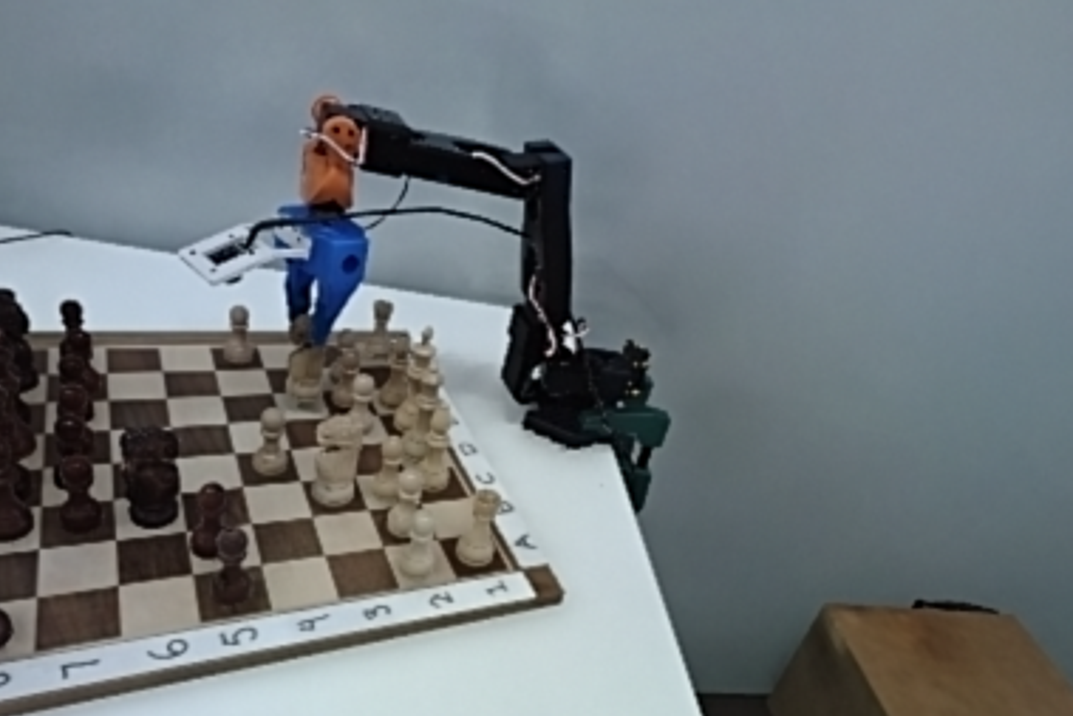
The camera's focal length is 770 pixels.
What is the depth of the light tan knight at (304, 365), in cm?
64.6
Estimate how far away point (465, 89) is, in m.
0.81
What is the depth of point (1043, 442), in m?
1.23
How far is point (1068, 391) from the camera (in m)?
1.18
